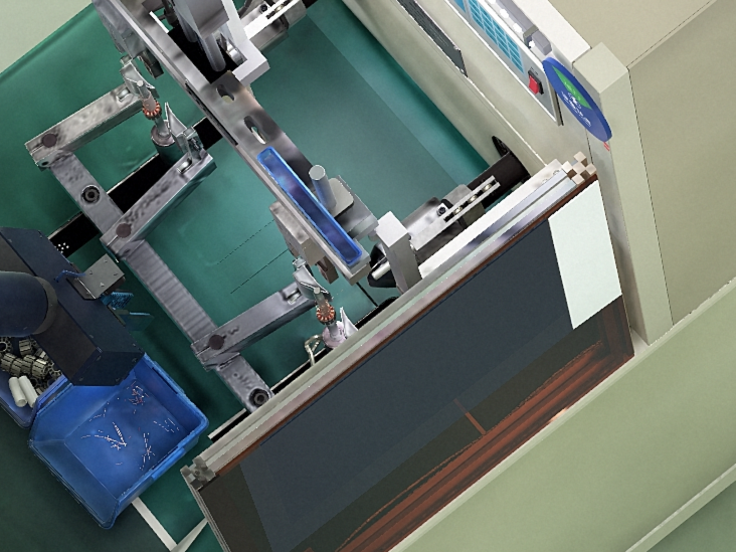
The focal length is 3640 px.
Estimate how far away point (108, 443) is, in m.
3.44
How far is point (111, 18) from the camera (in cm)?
325.1
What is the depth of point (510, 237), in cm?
295.4
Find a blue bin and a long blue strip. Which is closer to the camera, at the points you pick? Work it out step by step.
Blue bin: at (54, 432), depth ≈ 342.9 cm
Long blue strip: at (342, 249), depth ≈ 296.6 cm
Comparison: 296.6 < 342.9
Answer: long blue strip
